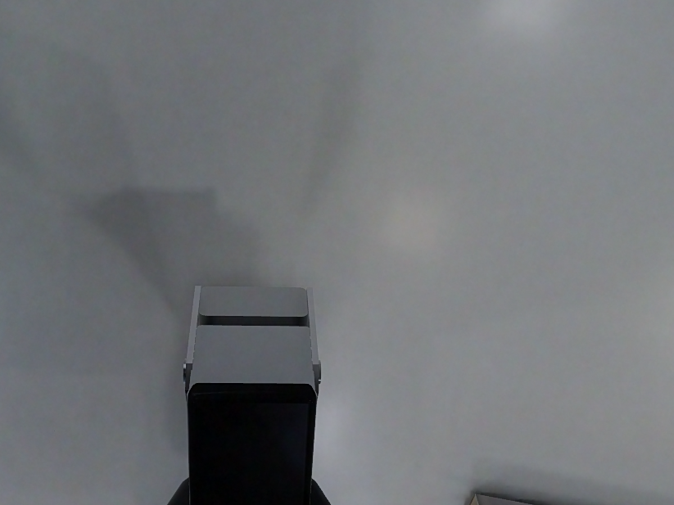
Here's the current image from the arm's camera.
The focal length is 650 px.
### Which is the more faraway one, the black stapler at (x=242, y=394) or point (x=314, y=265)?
point (x=314, y=265)

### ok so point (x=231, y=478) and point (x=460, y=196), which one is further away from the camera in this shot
point (x=460, y=196)

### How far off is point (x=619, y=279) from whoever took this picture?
~12.5 centimeters

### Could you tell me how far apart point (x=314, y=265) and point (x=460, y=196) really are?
~2.8 centimeters

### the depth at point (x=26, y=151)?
~10.2 centimeters

